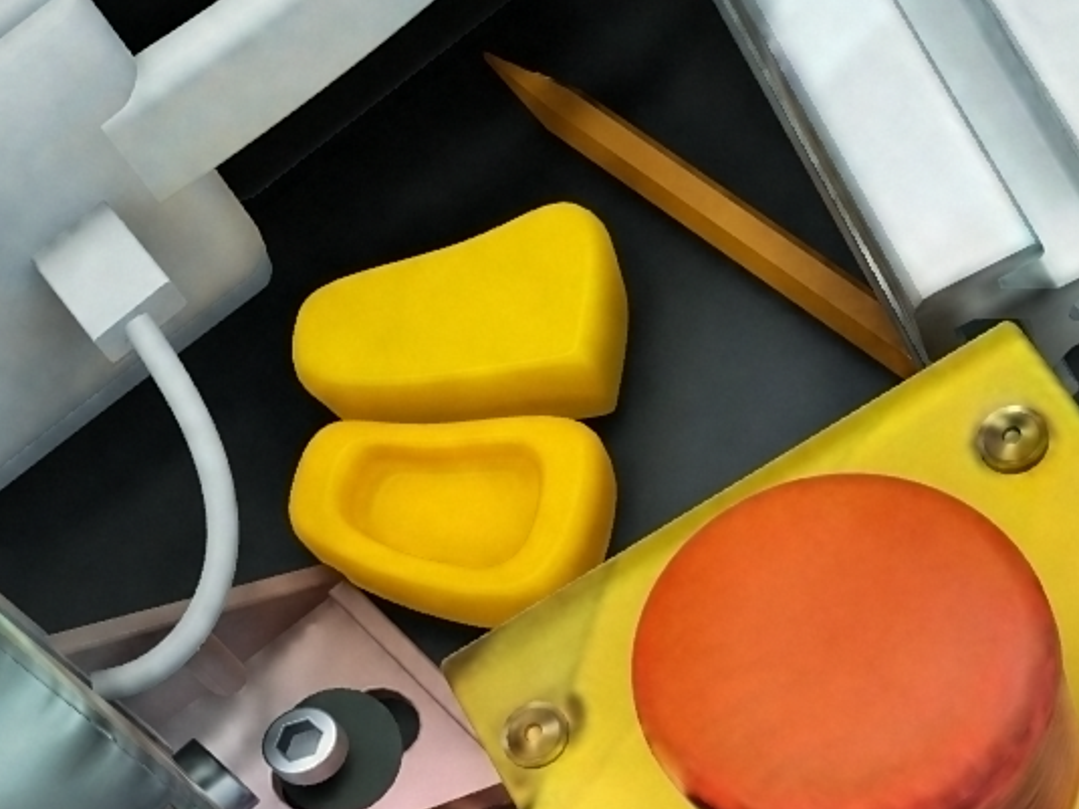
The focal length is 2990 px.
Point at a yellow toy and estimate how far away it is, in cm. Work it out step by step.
Pixel: (456, 553)
Opposite edges: (292, 527), (612, 519)
Span in the image = √((612 − 292)² + (527 − 519)²) = 320 px
Real span ≈ 4.1 cm
Distance from the camera = focal length × real span / span in the image = 2990 × 4.1 / 320 = 38.3 cm
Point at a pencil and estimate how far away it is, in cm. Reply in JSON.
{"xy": [850, 297], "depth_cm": 37.8}
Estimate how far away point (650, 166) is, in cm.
39.5
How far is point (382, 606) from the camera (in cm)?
38.8
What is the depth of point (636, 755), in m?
0.309
